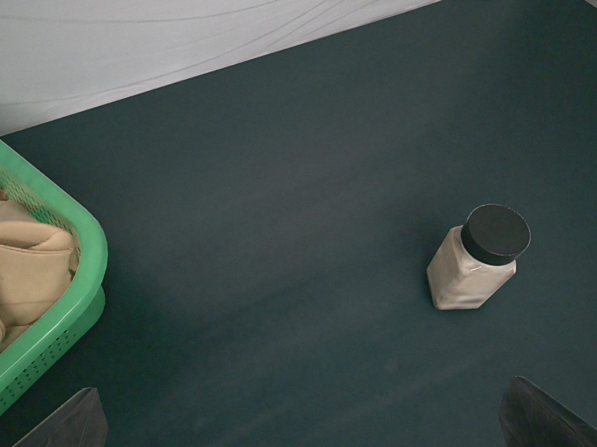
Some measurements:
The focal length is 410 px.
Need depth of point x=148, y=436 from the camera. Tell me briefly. 31.7 centimetres, roughly.
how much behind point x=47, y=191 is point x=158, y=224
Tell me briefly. 9.7 centimetres.
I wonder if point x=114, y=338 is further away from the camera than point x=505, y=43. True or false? false
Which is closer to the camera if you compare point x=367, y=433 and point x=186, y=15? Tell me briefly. point x=367, y=433
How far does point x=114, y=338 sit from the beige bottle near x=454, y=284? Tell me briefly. roughly 28.8 centimetres
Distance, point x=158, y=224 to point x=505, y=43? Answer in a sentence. I get 50.7 centimetres.
